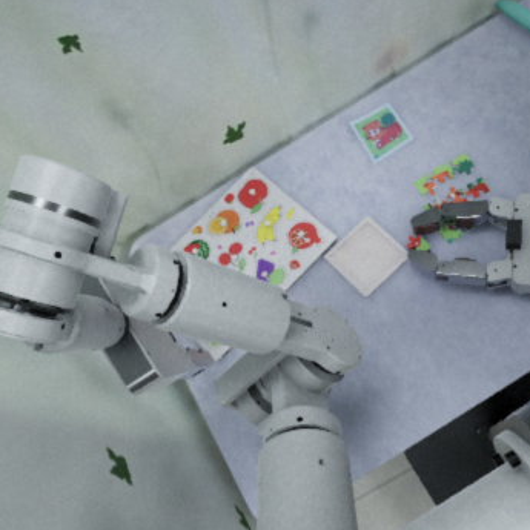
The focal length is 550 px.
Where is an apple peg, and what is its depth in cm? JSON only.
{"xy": [246, 195], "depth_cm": 101.7}
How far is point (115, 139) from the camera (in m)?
0.845
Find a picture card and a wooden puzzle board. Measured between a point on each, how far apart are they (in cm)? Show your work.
Picture card: pixel (374, 129), depth: about 102.1 cm
Wooden puzzle board: pixel (371, 266), depth: about 95.0 cm
Difference across the image: about 25.8 cm
Depth difference = 102.1 - 95.0 = 7.1 cm
Straight-line distance = sqrt(difference across the image^2 + depth difference^2) = sqrt(25.8^2 + 7.1^2) = 26.8 cm
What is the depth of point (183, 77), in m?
0.815
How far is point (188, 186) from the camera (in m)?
1.020
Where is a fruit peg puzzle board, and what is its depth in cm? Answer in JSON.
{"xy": [291, 211], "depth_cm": 99.5}
